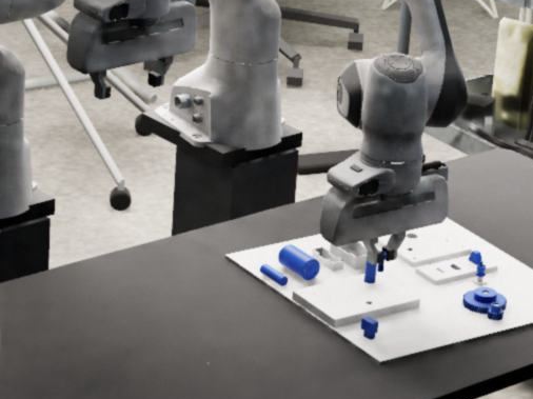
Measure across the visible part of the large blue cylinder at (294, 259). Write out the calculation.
True size ~ 6.5 cm
Opposite edges: (280, 250), (317, 273)
Apparent size = sqrt((317 - 280)**2 + (273 - 250)**2) = 44 px
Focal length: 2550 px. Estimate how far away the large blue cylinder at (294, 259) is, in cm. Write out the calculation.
Distance from the camera = focal length * true size / apparent size = 2550 * 6.5 / 44 = 376.7 cm
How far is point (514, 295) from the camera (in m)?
3.681
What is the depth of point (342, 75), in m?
3.553
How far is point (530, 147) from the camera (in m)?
4.989
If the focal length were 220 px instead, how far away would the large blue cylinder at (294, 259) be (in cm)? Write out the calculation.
Distance from the camera = focal length * true size / apparent size = 220 * 6.5 / 44 = 32.5 cm
